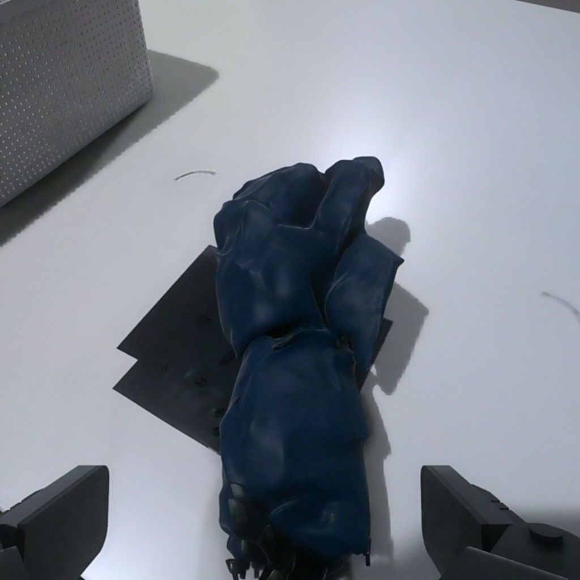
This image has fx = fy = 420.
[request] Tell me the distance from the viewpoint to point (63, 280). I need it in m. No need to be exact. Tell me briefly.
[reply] The depth of point (63, 280) is 0.30 meters.
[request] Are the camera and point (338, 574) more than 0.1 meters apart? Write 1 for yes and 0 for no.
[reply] 1
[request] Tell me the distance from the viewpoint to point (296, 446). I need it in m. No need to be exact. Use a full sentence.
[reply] Relative to the camera, point (296, 446) sits at a depth of 0.18 meters.
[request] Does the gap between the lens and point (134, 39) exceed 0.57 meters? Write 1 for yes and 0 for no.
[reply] 0
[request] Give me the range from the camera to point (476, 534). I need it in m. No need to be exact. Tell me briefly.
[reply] In camera coordinates, point (476, 534) has a depth of 0.08 meters.
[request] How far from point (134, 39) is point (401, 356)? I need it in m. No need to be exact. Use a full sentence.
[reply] In the real scene, point (401, 356) and point (134, 39) are separated by 0.37 meters, point to point.
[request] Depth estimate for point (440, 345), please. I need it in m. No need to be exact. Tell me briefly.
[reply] The range from the camera to point (440, 345) is 0.27 meters.
